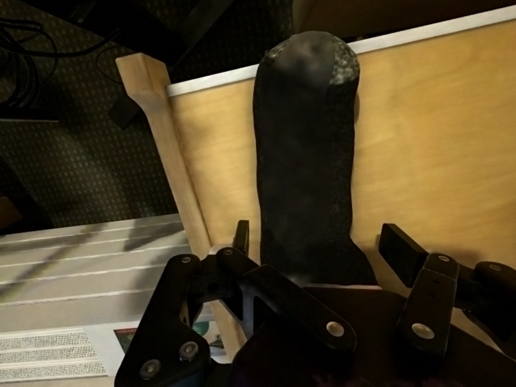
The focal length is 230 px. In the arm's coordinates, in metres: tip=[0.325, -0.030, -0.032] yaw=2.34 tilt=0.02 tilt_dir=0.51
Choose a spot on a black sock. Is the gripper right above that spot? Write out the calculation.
Black sock: pixel (306, 204)
Going straight down, the gripper lands at: (307, 219)
Offset right in the picture ≈ -0.002 m
Offset up in the picture ≈ 0.011 m
Picture right, in the arm's axes = (cos(yaw), sin(yaw)) = (cos(2.34), sin(2.34)) = (-0.696, 0.718)
Picture up, in the arm's axes = (-sin(yaw), cos(yaw)) = (-0.718, -0.696)
Move = offset right · picture right + offset up · picture up = -0.002 · (-0.696, 0.718) + 0.011 · (-0.718, -0.696) = (-0.007, -0.009) m
Goal = tip + move = (0.325, -0.030) + (-0.007, -0.009) = (0.318, -0.039) m
Length of the move = √((-0.007)² + (-0.009)²) = 0.011 m
Lined up (within 0.02 m)? 0.011 < 0.02, so yes
